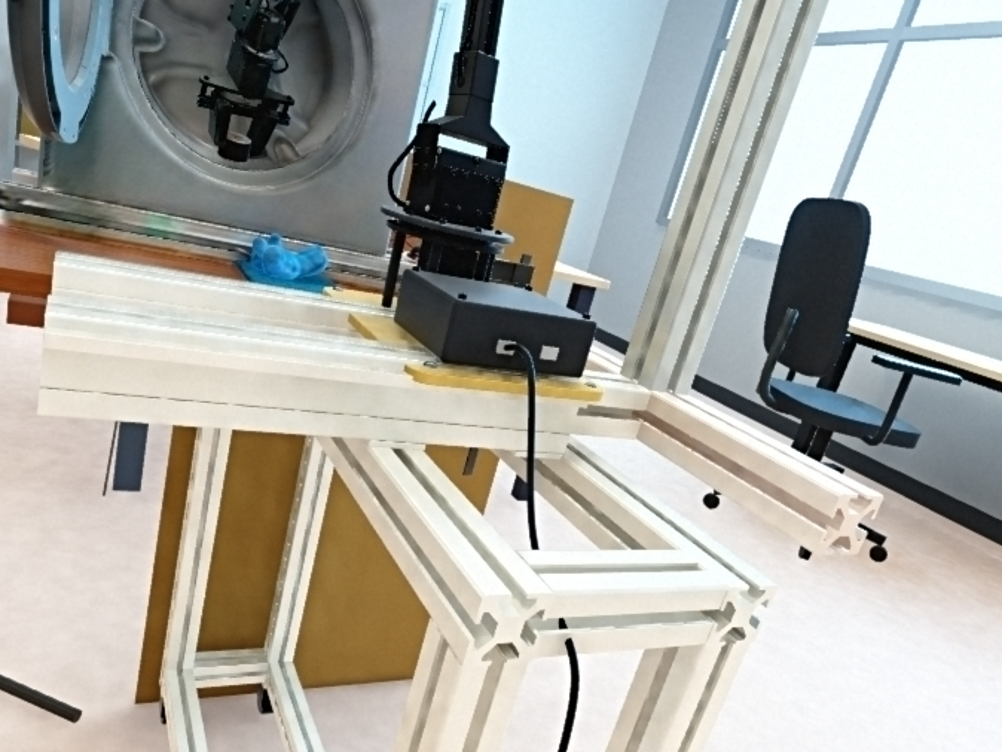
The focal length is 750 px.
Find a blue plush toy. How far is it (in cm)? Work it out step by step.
Pixel: (293, 265)
Endpoints: (252, 249), (325, 268)
Size in pixels = √((325 − 252)² + (268 − 249)²) = 75 px
Actual size ≈ 7.4 cm
Depth = focal length × actual size ÷ size in pixels = 750 × 7.4 ÷ 75 = 74.0 cm
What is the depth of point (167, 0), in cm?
79.4
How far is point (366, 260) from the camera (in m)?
0.861
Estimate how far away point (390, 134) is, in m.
0.826
